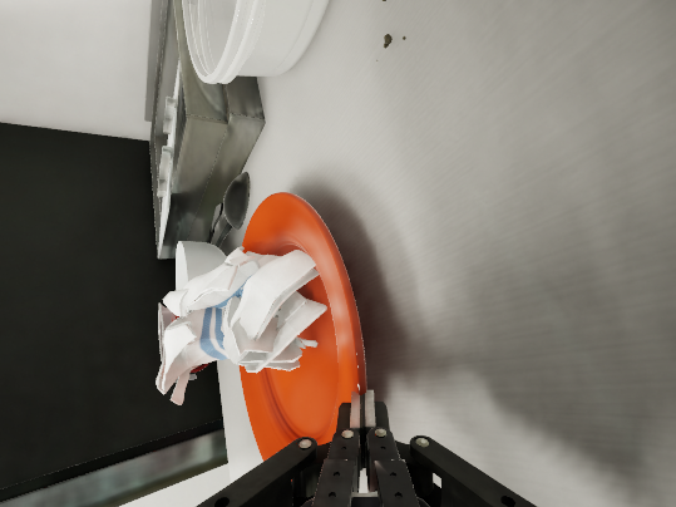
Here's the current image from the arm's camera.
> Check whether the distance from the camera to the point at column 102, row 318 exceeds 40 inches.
No
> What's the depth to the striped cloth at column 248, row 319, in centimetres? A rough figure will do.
25 centimetres.
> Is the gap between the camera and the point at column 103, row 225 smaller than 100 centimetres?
Yes
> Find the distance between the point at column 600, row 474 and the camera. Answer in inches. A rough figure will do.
Estimated at 5 inches.
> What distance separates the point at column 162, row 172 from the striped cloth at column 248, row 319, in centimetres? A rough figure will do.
roughly 39 centimetres
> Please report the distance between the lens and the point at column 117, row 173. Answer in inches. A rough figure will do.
About 30 inches from the camera.
